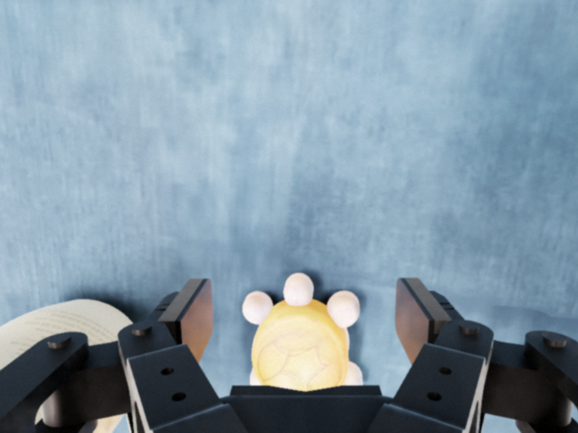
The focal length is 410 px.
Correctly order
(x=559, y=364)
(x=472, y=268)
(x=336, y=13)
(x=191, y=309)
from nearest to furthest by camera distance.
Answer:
(x=559, y=364)
(x=191, y=309)
(x=336, y=13)
(x=472, y=268)

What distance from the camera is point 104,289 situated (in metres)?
0.21

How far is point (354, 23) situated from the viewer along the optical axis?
170 millimetres

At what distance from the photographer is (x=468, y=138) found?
0.18 meters

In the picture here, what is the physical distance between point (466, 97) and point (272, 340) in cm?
13.5

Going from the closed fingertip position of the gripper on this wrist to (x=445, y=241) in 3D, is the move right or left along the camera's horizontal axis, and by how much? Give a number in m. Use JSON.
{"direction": "right", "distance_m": 0.067}

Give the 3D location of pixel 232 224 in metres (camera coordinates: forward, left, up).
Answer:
(0.198, 0.027, -0.004)

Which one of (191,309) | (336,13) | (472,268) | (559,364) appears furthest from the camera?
(472,268)

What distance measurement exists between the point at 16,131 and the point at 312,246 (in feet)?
0.50

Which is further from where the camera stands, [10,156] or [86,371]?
[10,156]

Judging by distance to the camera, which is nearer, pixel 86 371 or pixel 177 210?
pixel 86 371

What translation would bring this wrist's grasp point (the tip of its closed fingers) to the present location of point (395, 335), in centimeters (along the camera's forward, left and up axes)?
(5.1, -4.7, -2.7)

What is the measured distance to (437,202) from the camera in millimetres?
184

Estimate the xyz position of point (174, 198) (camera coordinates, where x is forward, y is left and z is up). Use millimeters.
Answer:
(198, 55, 8)

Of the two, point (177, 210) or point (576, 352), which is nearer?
point (576, 352)

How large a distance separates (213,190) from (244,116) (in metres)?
0.04

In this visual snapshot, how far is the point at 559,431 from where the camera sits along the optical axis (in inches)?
3.76

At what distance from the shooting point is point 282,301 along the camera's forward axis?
200mm

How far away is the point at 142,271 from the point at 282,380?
0.09 m

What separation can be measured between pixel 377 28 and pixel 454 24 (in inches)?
1.22

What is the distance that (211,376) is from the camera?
8.69 inches

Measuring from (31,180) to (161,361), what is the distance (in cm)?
16.4

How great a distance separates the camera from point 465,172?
0.589 feet

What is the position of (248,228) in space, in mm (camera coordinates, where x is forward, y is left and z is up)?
(198, 19, -6)

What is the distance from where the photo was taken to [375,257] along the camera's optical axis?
194 millimetres

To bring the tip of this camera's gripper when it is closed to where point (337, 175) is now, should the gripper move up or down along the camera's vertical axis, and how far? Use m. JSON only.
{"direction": "up", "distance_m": 0.051}

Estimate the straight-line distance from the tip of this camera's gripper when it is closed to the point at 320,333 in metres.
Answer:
0.04
